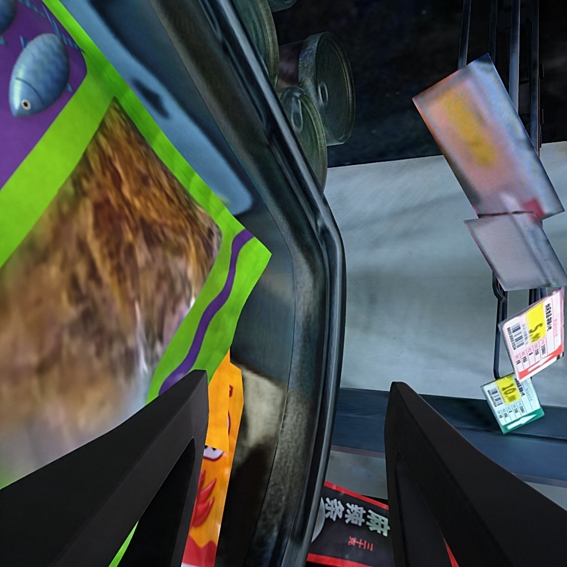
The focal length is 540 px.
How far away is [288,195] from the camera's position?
0.310m

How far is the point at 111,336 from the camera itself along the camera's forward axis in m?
0.211

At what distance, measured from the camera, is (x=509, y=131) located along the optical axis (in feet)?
0.789

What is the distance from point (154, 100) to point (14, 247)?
0.414ft

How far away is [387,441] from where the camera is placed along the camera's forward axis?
11.4cm

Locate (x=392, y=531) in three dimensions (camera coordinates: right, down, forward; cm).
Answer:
(2.1, 4.8, 10.4)

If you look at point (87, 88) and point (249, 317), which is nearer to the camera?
point (87, 88)

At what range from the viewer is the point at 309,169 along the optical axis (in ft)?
1.051

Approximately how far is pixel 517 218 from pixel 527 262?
0.044 m

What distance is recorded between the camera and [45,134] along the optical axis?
184 mm

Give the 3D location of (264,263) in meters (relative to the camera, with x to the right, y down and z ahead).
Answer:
(-0.011, -0.012, 0.312)

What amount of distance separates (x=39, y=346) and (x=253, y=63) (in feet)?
0.547

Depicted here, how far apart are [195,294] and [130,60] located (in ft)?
0.377

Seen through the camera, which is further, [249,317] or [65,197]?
[249,317]

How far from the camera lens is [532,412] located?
470 millimetres

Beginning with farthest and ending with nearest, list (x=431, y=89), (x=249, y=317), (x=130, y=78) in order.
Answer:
(x=249, y=317)
(x=130, y=78)
(x=431, y=89)

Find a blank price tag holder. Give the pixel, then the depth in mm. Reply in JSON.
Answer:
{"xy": [530, 266], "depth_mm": 318}

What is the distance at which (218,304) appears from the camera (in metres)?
0.278
